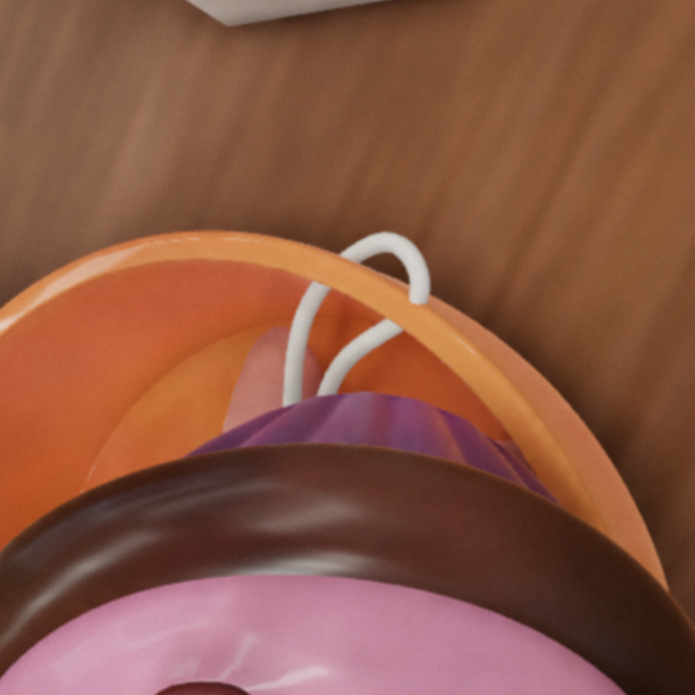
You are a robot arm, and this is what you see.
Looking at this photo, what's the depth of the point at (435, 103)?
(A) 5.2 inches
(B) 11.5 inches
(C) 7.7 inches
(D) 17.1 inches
A
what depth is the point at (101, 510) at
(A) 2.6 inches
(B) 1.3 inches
A
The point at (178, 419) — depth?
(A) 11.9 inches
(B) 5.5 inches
B
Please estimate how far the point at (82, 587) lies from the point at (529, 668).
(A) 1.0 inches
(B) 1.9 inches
A
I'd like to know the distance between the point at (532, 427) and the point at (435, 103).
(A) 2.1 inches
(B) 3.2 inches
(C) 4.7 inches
A
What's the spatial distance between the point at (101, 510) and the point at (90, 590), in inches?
0.2 inches.
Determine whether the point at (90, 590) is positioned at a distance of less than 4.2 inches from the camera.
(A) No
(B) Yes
B
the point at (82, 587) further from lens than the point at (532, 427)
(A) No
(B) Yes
A
